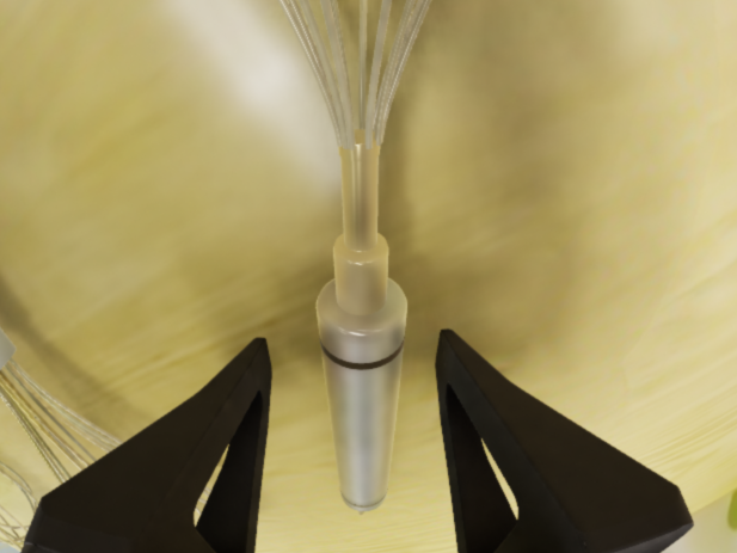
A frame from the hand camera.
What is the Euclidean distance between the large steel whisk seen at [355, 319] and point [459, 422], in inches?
~1.6 inches.
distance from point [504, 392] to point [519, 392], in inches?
~0.1 inches.
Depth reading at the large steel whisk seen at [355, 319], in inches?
~3.2 inches.
